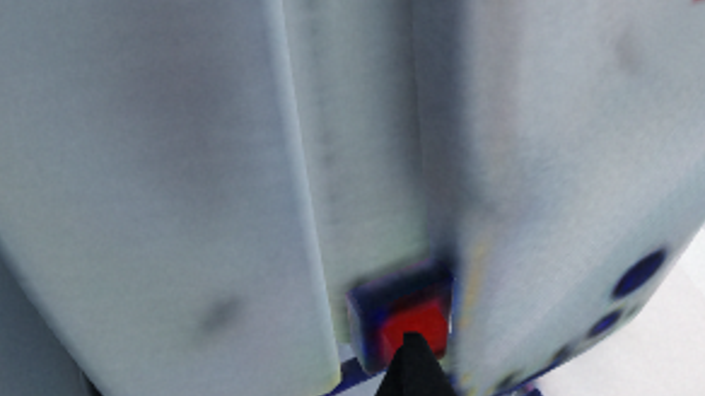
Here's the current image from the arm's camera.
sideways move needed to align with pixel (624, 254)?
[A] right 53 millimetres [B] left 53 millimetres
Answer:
[A]
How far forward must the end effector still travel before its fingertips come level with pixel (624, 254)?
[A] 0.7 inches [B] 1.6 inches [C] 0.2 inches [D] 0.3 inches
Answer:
[B]
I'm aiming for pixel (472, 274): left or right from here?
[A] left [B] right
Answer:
[B]
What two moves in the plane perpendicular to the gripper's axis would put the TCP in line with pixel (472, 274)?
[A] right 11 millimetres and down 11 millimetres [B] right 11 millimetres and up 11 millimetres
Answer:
[B]
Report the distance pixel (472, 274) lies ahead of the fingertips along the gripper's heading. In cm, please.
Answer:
1.2 centimetres
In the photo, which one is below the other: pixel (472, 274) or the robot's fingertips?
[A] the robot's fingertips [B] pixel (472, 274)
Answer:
[A]
